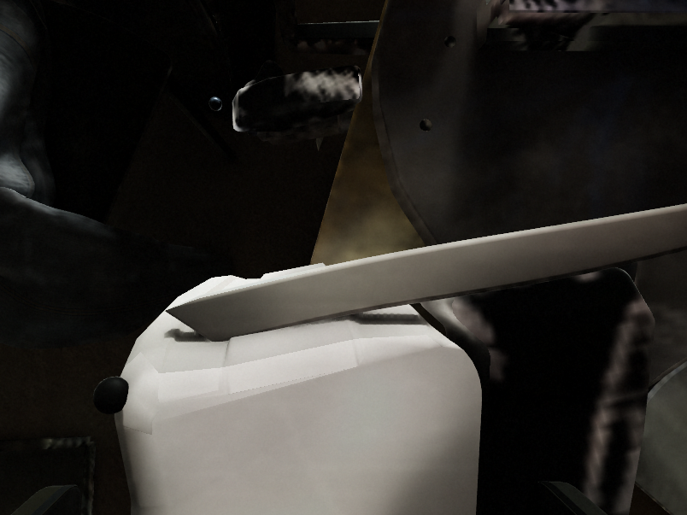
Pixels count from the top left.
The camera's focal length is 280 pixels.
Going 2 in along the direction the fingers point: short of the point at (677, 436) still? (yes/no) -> no
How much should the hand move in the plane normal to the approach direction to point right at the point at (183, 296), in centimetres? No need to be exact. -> 3 to the left / 4 up
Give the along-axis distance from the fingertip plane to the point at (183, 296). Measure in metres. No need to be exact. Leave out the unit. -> 0.01
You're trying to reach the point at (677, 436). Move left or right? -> right
